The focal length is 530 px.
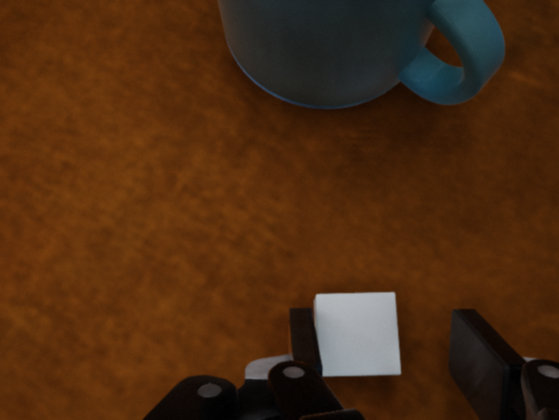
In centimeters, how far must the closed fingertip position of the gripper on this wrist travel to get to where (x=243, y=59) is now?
10.8

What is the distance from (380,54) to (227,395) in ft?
0.367

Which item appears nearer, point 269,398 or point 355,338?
point 269,398

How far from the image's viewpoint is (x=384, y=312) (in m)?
0.159

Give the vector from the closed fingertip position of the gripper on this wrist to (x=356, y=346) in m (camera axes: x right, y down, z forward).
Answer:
(-0.009, 0.002, -0.007)

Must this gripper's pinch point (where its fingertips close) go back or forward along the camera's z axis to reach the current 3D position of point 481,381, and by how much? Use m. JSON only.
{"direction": "back", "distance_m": 0.026}

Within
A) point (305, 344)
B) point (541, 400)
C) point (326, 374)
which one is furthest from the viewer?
point (326, 374)

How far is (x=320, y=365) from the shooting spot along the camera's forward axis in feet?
0.406

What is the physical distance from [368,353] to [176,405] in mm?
70

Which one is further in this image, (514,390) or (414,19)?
(414,19)

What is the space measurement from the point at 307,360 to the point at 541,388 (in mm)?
51

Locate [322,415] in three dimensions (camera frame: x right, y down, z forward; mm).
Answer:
(8, 36, 93)

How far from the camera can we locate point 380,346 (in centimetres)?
15.7

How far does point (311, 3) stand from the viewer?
136 millimetres

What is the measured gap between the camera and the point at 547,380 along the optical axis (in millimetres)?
115

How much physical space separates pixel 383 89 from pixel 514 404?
0.385 feet

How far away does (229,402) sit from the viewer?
10.7 centimetres

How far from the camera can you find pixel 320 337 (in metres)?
0.158

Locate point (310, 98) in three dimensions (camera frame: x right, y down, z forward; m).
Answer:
(0.011, -0.041, 0.192)

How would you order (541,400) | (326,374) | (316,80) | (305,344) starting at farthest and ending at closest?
(316,80) → (326,374) → (305,344) → (541,400)

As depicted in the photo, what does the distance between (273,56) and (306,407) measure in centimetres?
11.2

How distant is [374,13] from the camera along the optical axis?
0.459ft

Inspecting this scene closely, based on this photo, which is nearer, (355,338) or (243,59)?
(355,338)

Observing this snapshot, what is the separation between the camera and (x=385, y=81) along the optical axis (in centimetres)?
18.9

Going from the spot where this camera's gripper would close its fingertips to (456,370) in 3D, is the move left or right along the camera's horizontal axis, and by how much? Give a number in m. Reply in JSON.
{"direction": "right", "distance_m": 0.021}

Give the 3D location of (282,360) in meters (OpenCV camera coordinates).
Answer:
(0.001, 0.038, 0.134)
